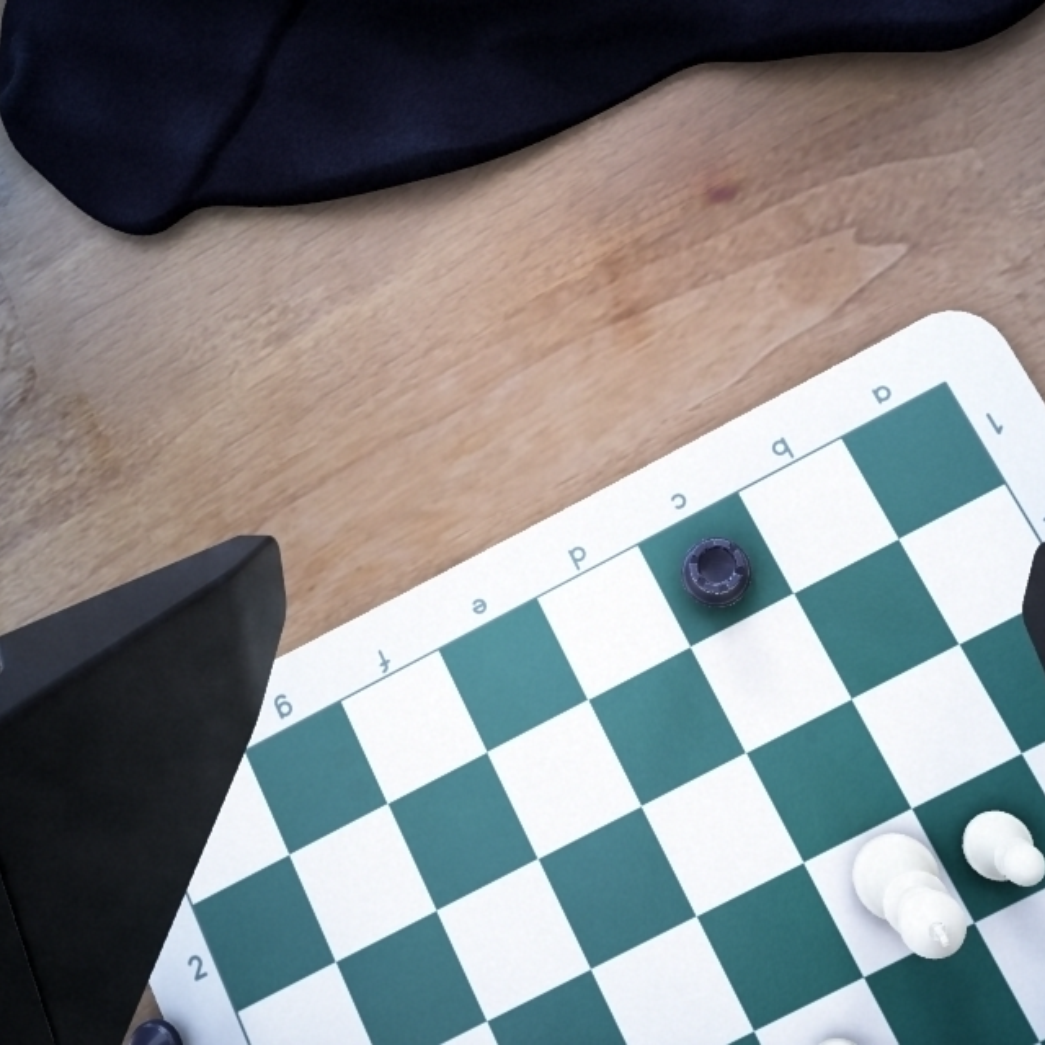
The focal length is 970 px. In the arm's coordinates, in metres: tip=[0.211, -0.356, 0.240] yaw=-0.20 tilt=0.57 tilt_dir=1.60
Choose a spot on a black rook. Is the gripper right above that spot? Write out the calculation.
Black rook: pixel (714, 567)
Going straight down, the gripper lands at: (692, 616)
Offset right in the image ≈ 0.007 m
Offset up in the image ≈ 0.015 m
Image right, in the arm's axes = (cos(yaw), sin(yaw)) = (cos(-0.20), sin(-0.20)) = (0.980, -0.199)
Image up, in the arm's axes = (-sin(yaw), cos(yaw)) = (0.199, 0.980)
Move = offset right · image right + offset up · image up = 0.007 · (0.980, -0.199) + 0.015 · (0.199, 0.980) = (0.010, 0.013) m
Target = tip + move = (0.211, -0.356) + (0.010, 0.013) = (0.221, -0.343) m
Distance to move = √(0.010² + 0.013²) = 0.016 m
Lined up (within 0.02 m)? 0.016 < 0.02, so yes
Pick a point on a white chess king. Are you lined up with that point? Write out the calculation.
White chess king: pixel (900, 889)
Going straight down, the gripper lands at: (692, 616)
Offset right in the image ≈ 0.057 m
Offset up in the image ≈ -0.076 m
Image right, in the arm's axes = (cos(yaw), sin(yaw)) = (cos(-0.20), sin(-0.20)) = (0.980, -0.199)
Image up, in the arm's axes = (-sin(yaw), cos(yaw)) = (0.199, 0.980)
Move = offset right · image right + offset up · image up = 0.057 · (0.980, -0.199) + (-0.076) · (0.199, 0.980) = (0.041, -0.086) m
Target = tip + move = (0.211, -0.356) + (0.041, -0.086) = (0.252, -0.442) m
Distance to move = √(0.041² + (-0.086)²) = 0.095 m
Lined up (within 0.02 m)? 0.095 ≥ 0.02, so no
